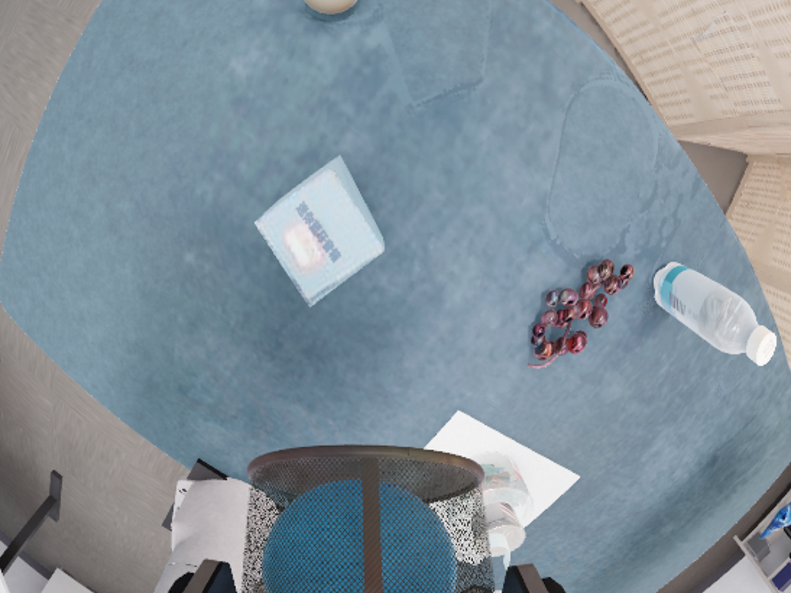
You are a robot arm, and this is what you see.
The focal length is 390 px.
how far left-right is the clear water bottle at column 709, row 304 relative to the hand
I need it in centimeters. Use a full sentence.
In the left-right direction, the clear water bottle at column 709, row 304 is displaced from the claw by 30.4 centimeters to the right.
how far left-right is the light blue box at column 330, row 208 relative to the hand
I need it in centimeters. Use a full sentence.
In the left-right direction, the light blue box at column 330, row 208 is displaced from the claw by 3.2 centimeters to the left.
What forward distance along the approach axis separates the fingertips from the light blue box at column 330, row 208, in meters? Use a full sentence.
The remaining forward travel before the fingers are even with the light blue box at column 330, row 208 is 0.181 meters.
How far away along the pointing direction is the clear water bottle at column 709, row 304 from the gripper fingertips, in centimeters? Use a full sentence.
Along the gripper's pointing direction, the clear water bottle at column 709, row 304 lies ahead of the fingertips by 17.4 centimeters.
